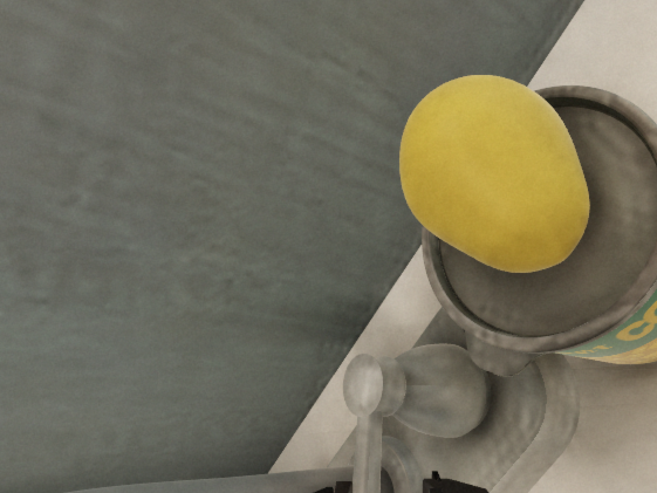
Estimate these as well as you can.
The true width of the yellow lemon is 39 mm.
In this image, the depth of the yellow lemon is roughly 80 mm.
